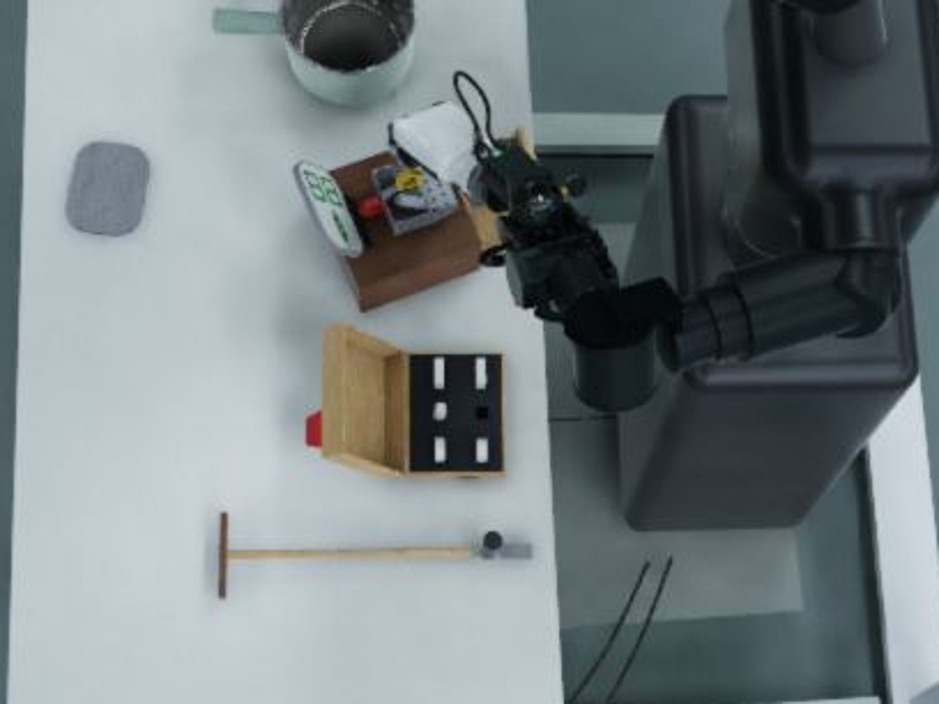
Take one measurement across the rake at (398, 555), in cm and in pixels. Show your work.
Actual size ≈ 34.8 cm
Edges: (219, 555), (533, 555)
Size in the image = 533 − 219 = 314 px
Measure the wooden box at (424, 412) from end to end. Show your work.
Actual size ≈ 22.2 cm
Edges: (322, 394), (506, 427)
Size in the image = √((506 − 322)² + (427 − 394)²) = 187 px
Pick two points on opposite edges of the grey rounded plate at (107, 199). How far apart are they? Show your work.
Actual size ≈ 8.6 cm
Edges: (71, 181), (144, 196)
Size in the image = √((144 − 71)² + (196 − 181)²) = 75 px
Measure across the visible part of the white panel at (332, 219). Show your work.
Actual size ≈ 11.6 cm
Edges: (308, 163), (348, 254)
Size in the image = √((348 − 308)² + (254 − 163)²) = 99 px
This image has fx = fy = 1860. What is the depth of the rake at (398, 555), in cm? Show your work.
Distance = focal length × actual size ÷ size in the image = 1860 × 34.8 ÷ 314 = 206.1 cm
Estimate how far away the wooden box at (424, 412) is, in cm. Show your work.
Distance = focal length × actual size ÷ size in the image = 1860 × 22.2 ÷ 187 = 220.8 cm
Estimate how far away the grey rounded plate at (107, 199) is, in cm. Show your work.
Distance = focal length × actual size ÷ size in the image = 1860 × 8.6 ÷ 75 = 213.3 cm
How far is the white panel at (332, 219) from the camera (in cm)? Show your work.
Distance = focal length × actual size ÷ size in the image = 1860 × 11.6 ÷ 99 = 217.9 cm
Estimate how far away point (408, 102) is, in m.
2.29
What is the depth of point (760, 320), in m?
1.76
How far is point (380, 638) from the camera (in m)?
2.09
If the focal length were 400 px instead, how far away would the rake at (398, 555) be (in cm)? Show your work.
Distance = focal length × actual size ÷ size in the image = 400 × 34.8 ÷ 314 = 44.3 cm
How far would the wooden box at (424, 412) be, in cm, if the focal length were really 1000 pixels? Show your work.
Distance = focal length × actual size ÷ size in the image = 1000 × 22.2 ÷ 187 = 118.7 cm
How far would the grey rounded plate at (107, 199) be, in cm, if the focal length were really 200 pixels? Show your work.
Distance = focal length × actual size ÷ size in the image = 200 × 8.6 ÷ 75 = 22.9 cm
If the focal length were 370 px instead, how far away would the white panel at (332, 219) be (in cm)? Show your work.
Distance = focal length × actual size ÷ size in the image = 370 × 11.6 ÷ 99 = 43.4 cm
